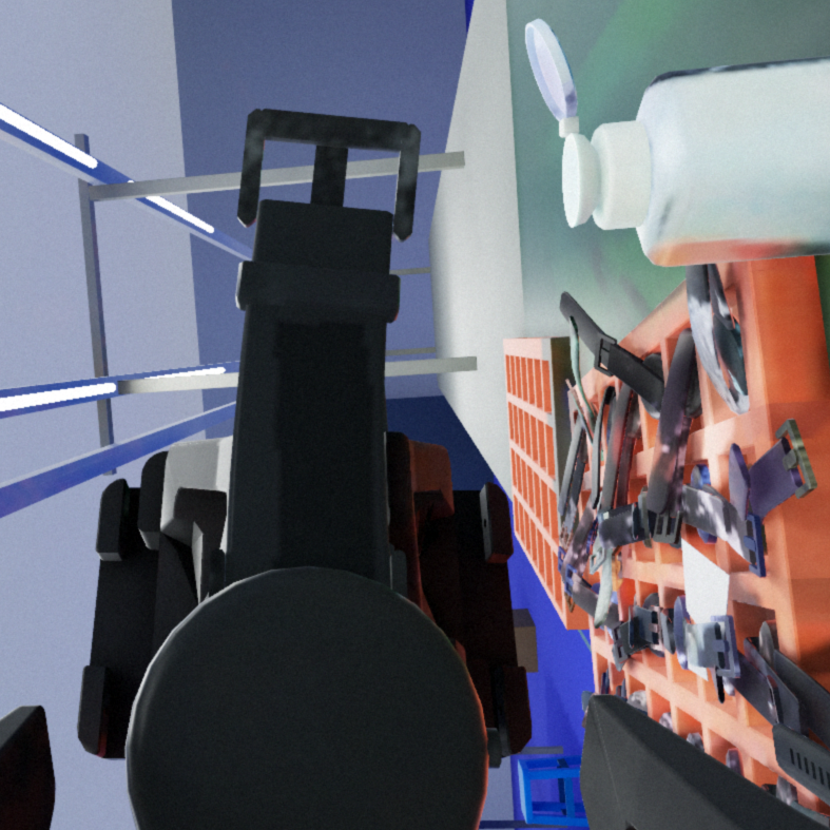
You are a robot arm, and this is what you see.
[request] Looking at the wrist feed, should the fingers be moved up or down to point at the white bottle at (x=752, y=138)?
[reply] Up.
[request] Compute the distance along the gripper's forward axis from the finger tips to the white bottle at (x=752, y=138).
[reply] 24.4 cm.
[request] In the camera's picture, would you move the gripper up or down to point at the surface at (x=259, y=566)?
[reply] Up.
